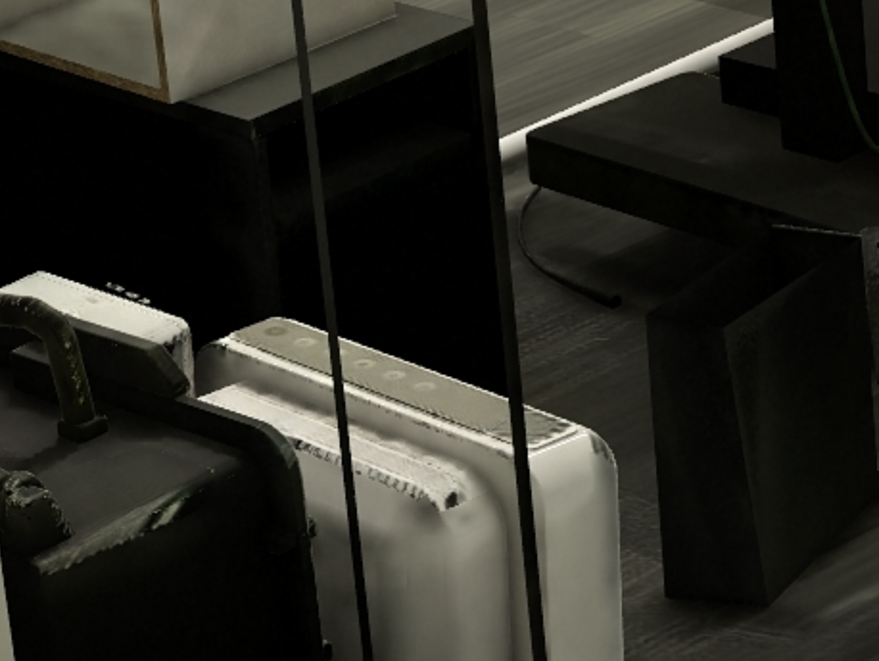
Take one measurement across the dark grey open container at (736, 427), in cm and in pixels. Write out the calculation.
Physical size ≈ 35.7 cm
Opposite edges: (751, 240), (775, 599)
Apparent size = √((775 − 751)² + (599 − 240)²) = 360 px
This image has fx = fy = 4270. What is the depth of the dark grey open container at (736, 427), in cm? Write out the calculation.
Depth = focal length × physical size / apparent size = 4270 × 35.7 / 360 = 423.4 cm
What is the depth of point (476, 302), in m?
4.321
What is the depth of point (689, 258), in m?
4.887
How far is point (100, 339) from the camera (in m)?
3.222
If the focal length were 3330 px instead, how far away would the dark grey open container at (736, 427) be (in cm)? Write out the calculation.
Depth = focal length × physical size / apparent size = 3330 × 35.7 / 360 = 330.2 cm
